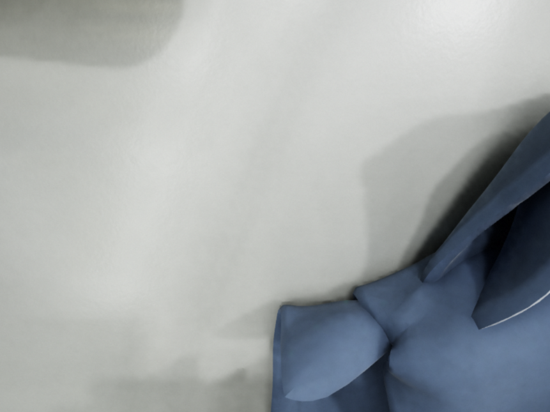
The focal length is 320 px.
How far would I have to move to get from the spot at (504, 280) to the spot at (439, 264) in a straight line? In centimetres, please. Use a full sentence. Between the spot at (504, 280) and the spot at (439, 264), the distance is 2.0 centimetres.
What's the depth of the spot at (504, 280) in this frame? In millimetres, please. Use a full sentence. Relative to the camera, the spot at (504, 280) sits at a depth of 102 millimetres.
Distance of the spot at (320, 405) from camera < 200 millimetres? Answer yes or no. yes
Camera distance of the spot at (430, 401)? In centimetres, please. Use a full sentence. The camera is separated from the spot at (430, 401) by 11.0 centimetres.
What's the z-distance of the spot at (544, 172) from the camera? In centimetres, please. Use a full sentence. Along the camera's viewing axis, the spot at (544, 172) is 8.3 centimetres out.
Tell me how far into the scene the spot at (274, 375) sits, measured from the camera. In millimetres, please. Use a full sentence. Looking through the camera, the spot at (274, 375) is about 159 millimetres away.
